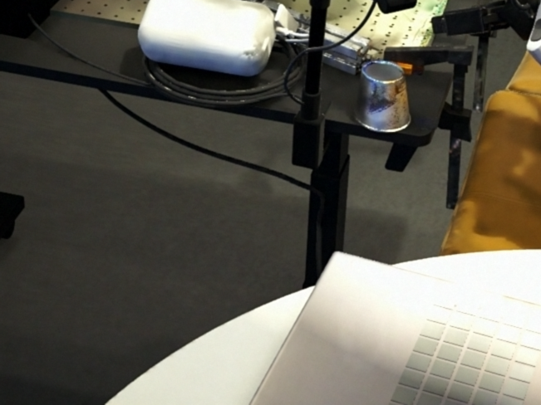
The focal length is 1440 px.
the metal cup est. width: 0.06m.
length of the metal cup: 0.09m.
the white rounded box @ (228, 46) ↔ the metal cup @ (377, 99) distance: 0.21m.
